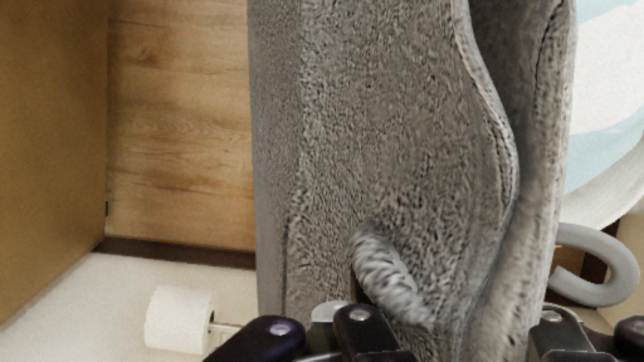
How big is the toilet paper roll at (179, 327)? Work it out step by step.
Real span ≈ 11.6 cm
Edge pixels: (176, 351), (185, 285)
Apparent span = √((185 − 176)² + (351 − 285)²) = 67 px
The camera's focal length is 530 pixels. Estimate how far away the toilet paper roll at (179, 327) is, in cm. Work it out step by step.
Distance from the camera = focal length × real span ÷ apparent span = 530 × 11.6 ÷ 67 = 91.8 cm
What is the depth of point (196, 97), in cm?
134.6
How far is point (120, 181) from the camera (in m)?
1.41
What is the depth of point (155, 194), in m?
1.42
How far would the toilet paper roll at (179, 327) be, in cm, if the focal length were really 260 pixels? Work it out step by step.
Distance from the camera = focal length × real span ÷ apparent span = 260 × 11.6 ÷ 67 = 45.0 cm
